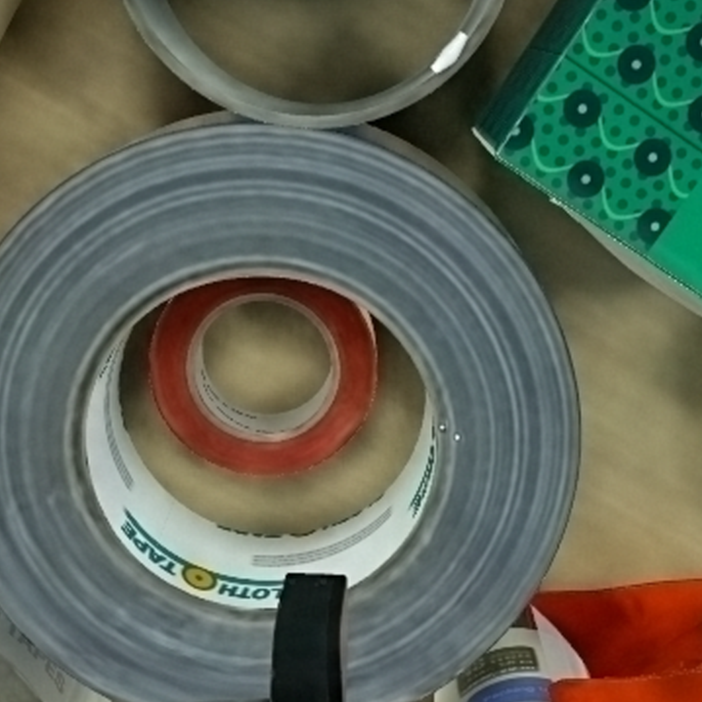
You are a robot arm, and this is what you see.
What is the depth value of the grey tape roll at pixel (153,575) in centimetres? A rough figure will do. 32cm
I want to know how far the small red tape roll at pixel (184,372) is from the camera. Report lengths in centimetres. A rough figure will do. 34cm
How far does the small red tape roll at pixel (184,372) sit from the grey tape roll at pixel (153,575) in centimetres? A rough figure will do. 5cm
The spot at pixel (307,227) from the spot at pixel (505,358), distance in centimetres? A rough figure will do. 5cm
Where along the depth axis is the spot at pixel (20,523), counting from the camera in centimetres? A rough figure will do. 32cm
